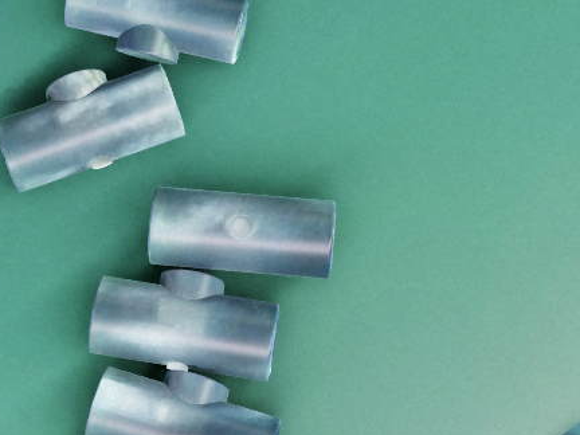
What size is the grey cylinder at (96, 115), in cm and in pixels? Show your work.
True size ≈ 10.9 cm
Edge pixels: (1, 148), (171, 91)
Apparent size = sqrt((171 - 1)^2 + (148 - 91)^2) = 179 px
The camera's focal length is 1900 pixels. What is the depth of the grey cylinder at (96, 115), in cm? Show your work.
Distance = focal length * true size / apparent size = 1900 * 10.9 / 179 = 115.7 cm
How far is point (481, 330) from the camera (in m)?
1.160
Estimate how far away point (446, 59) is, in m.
1.198
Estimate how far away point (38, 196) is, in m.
1.197
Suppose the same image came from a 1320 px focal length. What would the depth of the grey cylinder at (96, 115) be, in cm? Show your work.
Distance = focal length * true size / apparent size = 1320 * 10.9 / 179 = 80.4 cm
